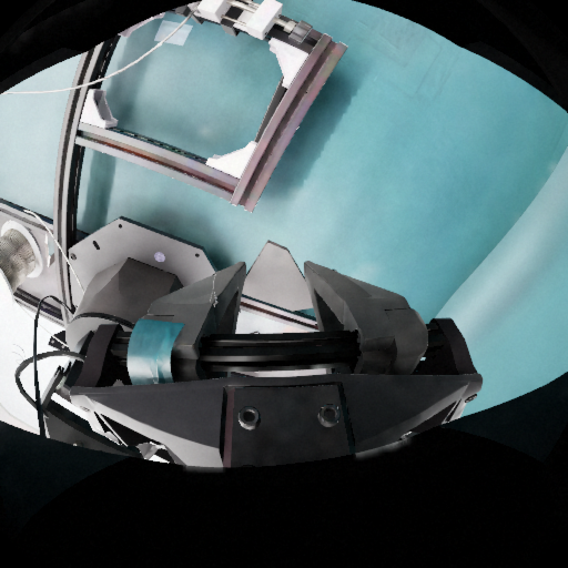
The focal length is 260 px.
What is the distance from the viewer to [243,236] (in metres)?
0.257

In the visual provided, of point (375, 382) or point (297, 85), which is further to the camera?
point (297, 85)

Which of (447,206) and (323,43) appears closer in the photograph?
(323,43)

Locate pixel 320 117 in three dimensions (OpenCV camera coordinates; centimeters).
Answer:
(3.1, -14.3, 18.8)

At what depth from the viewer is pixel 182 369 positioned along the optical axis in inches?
3.02

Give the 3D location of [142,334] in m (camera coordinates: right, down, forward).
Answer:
(-0.047, 0.017, 0.076)

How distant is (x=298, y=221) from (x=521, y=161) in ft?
0.986

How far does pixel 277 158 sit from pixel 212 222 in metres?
0.104

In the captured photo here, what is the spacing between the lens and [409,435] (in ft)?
0.269

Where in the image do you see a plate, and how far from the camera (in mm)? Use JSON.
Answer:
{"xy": [264, 275], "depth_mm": 167}

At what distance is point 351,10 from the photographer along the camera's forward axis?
12.3 centimetres

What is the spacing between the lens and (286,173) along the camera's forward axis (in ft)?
0.721

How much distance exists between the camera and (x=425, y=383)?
66mm

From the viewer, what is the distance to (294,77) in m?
0.135

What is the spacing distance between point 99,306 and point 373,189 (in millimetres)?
267

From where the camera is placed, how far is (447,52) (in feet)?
0.452

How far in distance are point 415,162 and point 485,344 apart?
0.875 feet

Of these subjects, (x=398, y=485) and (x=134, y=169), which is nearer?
(x=398, y=485)
